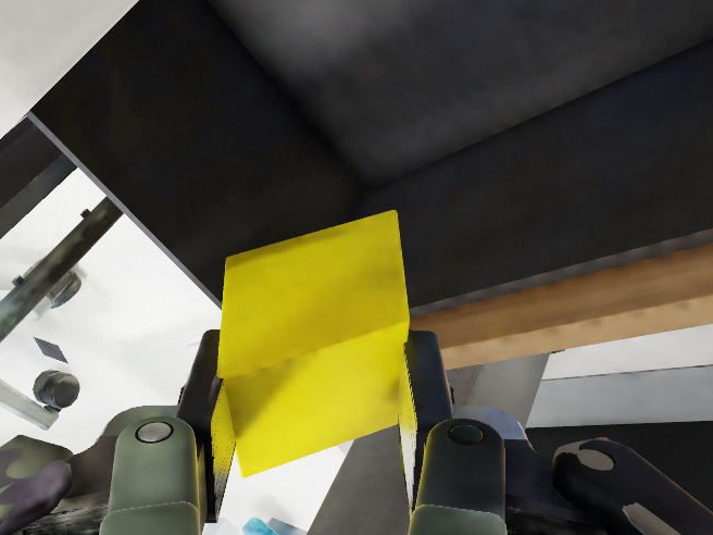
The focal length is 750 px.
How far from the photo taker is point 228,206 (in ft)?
1.018

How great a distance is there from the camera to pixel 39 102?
0.264 metres

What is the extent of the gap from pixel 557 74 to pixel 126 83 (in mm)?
165

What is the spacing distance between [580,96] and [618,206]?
8.8cm

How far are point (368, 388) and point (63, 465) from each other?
6.7 cm

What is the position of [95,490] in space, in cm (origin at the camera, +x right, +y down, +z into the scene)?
(-3.9, 3.3, 11.0)

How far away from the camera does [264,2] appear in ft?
1.040

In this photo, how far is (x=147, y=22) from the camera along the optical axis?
30.4 centimetres

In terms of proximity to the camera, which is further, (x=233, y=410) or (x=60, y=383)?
(x=60, y=383)

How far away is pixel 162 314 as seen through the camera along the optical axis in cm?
100.3

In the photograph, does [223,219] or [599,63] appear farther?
[223,219]

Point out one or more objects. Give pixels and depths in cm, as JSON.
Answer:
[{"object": "yellow block", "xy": [329, 326], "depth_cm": 14.4}]

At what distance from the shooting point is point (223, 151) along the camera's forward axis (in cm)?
31.5

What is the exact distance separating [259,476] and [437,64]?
3.463ft

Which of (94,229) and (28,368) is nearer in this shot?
(94,229)

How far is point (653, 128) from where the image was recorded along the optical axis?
0.233 metres

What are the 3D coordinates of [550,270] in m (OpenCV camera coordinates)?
(0.055, 0.001, 0.212)

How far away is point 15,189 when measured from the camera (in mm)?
321
